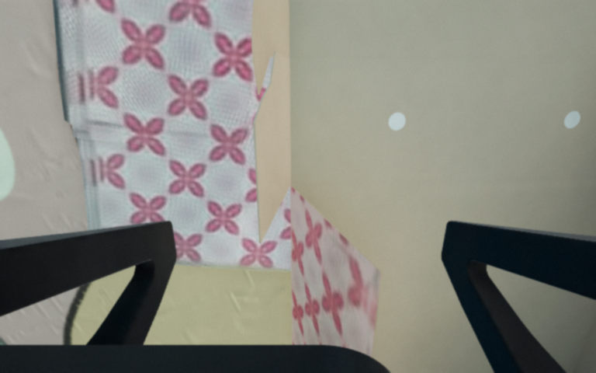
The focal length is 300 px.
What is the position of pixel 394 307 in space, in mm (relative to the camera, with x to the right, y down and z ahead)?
(58, 72, 181)

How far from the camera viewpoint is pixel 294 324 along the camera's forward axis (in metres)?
0.17

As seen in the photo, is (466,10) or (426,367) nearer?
(466,10)

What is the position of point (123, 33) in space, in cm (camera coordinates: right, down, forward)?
(-7.3, -6.4, 12.6)

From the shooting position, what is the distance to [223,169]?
0.15 metres

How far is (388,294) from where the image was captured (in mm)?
178

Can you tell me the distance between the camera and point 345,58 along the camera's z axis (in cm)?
13.4

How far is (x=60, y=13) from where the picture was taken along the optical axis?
123mm

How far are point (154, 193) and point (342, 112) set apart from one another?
0.10m

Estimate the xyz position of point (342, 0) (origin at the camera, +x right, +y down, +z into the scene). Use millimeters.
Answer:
(19, -78, 127)

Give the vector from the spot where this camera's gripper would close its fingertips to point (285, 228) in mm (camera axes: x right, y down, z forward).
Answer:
(-10, 5, 59)

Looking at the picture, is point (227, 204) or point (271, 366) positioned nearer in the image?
point (271, 366)

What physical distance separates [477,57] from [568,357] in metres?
0.21

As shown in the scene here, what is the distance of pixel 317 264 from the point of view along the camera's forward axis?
129 millimetres

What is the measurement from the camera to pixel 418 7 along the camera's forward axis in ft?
0.42

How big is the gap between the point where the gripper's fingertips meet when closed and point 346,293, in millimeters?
24

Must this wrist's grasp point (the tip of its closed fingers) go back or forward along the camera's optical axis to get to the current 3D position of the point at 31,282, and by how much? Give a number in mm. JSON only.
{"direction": "back", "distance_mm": 52}

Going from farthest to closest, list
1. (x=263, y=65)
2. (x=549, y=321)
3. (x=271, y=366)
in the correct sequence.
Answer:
1. (x=549, y=321)
2. (x=263, y=65)
3. (x=271, y=366)

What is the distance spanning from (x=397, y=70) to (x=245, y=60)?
0.07 metres

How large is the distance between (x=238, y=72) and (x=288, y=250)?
0.09 meters

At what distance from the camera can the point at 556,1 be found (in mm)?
132

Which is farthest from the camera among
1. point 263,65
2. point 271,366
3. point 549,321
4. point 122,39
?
point 549,321

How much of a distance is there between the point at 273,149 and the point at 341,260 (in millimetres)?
45

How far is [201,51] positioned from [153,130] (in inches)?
1.63

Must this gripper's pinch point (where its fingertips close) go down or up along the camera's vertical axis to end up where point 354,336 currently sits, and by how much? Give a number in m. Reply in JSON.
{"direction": "down", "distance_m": 0.034}

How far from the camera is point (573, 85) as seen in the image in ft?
0.47
